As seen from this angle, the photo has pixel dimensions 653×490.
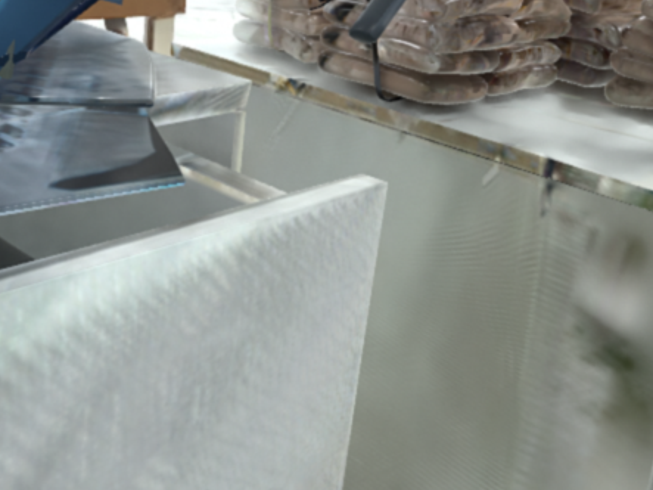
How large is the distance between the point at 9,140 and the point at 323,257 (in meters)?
0.171

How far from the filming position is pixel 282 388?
0.528 meters

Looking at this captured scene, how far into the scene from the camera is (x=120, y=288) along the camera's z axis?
0.408 m

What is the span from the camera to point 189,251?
434 millimetres

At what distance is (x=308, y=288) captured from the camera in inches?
20.34

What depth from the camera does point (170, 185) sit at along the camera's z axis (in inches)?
17.83

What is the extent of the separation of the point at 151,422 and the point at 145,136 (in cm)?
14.3

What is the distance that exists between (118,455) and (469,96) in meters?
0.694

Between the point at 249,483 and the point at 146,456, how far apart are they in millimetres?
90

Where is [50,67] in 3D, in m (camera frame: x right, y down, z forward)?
(-0.161, -0.104, 0.562)

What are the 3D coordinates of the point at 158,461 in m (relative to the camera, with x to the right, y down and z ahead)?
(-0.079, 0.102, 0.465)

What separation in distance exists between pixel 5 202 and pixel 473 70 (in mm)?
707

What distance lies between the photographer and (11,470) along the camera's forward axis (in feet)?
1.287

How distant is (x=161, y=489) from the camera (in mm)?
473

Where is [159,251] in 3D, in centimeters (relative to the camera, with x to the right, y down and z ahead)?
(-7.2, 0.3, 41.9)

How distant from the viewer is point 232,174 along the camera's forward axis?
0.584m

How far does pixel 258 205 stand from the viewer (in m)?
0.483
